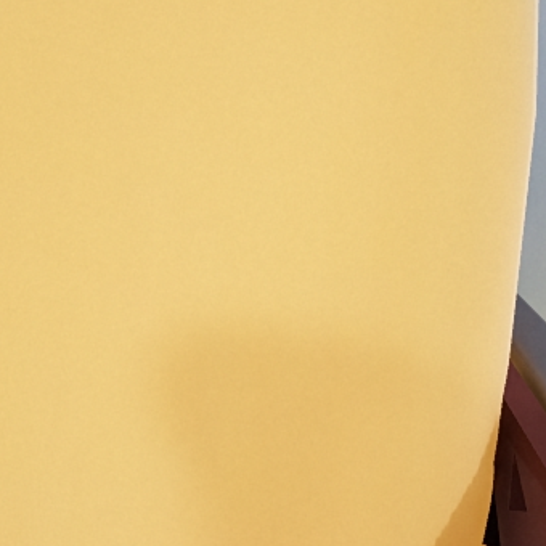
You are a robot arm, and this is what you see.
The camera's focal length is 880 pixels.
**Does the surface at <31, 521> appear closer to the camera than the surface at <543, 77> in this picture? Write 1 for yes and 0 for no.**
1

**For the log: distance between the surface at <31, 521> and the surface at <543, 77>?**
Approximately 0.100 metres

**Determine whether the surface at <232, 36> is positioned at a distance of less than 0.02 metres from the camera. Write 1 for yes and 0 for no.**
0

